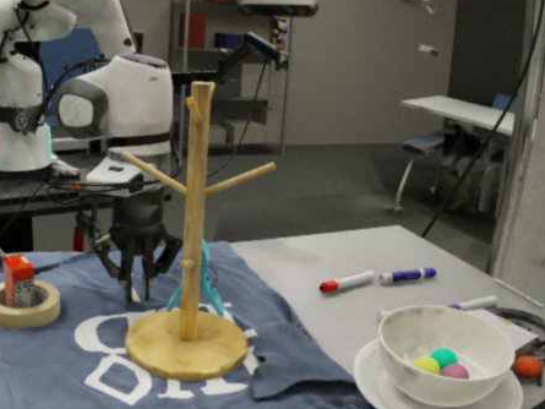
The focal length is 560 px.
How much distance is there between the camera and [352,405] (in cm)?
63.4

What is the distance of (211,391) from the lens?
2.109 feet

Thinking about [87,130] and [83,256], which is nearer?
[87,130]

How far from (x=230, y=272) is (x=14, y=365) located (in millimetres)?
429

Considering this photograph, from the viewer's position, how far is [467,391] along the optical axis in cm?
59.2

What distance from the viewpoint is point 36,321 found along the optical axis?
0.716 metres

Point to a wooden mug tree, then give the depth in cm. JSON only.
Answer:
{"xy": [195, 334], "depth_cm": 72.3}

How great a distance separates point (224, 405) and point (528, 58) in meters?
1.321

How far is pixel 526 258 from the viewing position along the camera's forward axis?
5.287 ft

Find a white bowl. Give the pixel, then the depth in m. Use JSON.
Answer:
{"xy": [441, 331], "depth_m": 0.748}

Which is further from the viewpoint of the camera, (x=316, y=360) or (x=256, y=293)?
(x=256, y=293)

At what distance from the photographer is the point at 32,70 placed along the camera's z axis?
3.576 ft

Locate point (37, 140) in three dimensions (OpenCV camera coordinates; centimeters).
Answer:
(-50.9, -14.0, 114.2)

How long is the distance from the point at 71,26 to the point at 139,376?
798 millimetres

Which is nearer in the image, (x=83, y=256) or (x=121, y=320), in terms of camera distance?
(x=121, y=320)

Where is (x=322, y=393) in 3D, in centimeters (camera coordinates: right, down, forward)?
(6.5, 22.9, 65.8)

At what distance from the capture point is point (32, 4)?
1.005m

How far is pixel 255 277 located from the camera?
0.964 metres

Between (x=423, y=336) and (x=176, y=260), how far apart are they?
0.462 metres
